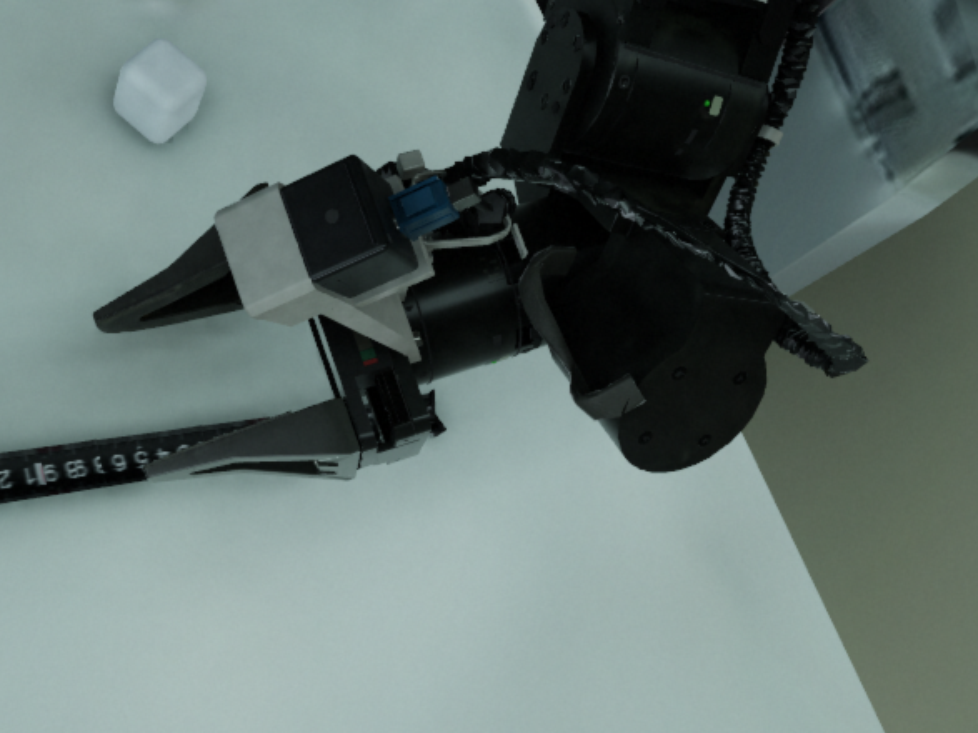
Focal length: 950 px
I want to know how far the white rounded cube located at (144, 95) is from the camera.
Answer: 458 millimetres.
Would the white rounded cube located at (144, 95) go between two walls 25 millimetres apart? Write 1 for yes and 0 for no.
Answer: 0
